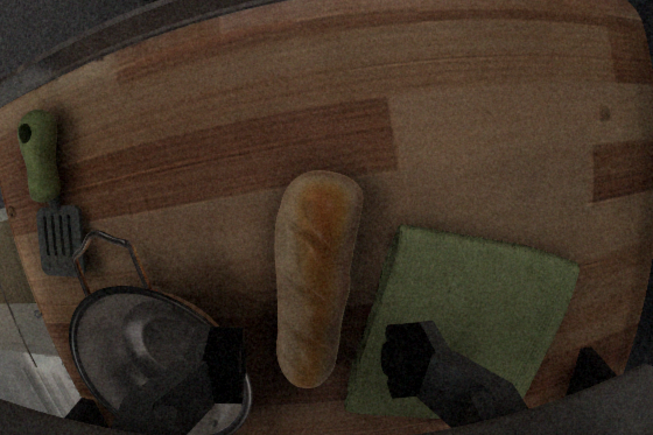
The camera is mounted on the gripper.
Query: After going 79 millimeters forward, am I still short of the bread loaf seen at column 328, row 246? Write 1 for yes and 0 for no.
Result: 0
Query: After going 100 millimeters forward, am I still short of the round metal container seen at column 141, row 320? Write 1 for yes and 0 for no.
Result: 0
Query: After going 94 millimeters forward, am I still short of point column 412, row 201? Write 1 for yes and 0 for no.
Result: 0
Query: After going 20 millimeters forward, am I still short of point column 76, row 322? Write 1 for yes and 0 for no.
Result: 1
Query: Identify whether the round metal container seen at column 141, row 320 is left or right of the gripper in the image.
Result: Left.
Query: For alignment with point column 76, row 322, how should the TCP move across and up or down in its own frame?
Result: 111 millimeters to the left, then 27 millimeters down.
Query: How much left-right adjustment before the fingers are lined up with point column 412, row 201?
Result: 46 millimeters to the right.
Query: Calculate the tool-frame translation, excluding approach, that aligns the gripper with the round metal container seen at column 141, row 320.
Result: 86 millimeters to the left, then 41 millimeters down.
